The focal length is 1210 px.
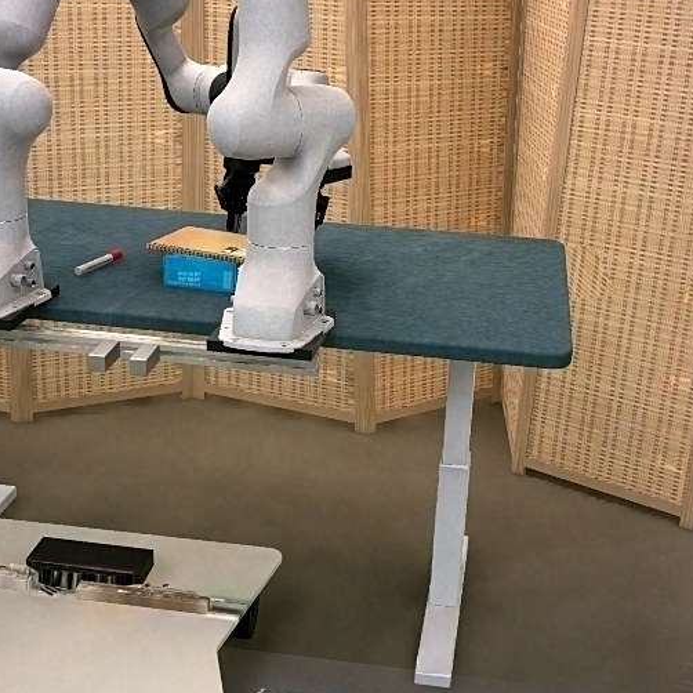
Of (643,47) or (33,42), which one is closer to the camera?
(33,42)

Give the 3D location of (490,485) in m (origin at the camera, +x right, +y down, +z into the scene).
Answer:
(0.378, 0.363, 3.161)

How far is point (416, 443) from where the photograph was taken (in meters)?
3.383

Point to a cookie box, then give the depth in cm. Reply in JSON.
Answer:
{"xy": [191, 274], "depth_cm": 221.8}

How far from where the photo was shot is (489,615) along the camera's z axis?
2.586 metres

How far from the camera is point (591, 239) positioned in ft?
9.651

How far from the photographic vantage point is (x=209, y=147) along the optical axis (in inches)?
131.84

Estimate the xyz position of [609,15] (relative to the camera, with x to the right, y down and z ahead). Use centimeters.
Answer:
(60.1, -75.5, 277.7)

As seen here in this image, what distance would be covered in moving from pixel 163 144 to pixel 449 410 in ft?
4.422

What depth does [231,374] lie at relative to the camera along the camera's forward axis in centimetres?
355.6

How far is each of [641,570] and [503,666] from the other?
533 mm

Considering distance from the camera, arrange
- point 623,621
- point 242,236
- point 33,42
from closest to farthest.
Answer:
point 33,42, point 242,236, point 623,621

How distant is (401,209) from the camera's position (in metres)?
3.285

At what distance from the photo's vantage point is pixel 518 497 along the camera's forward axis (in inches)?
122.10

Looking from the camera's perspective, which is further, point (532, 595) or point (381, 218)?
point (381, 218)

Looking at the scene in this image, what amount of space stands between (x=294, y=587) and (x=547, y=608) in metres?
0.553

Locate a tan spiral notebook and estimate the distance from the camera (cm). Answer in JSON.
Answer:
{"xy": [178, 240], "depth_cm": 229.2}

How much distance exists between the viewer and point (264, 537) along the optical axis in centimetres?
285.9

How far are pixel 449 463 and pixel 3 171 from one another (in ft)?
3.396
